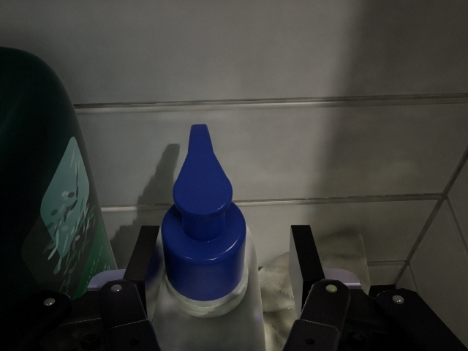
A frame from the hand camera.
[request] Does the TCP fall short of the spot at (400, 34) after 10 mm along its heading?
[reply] Yes.
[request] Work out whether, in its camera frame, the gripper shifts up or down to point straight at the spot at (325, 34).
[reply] The answer is up.
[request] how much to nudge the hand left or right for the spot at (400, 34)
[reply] My estimate is 67 mm right.
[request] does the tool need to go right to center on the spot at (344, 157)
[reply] Yes.
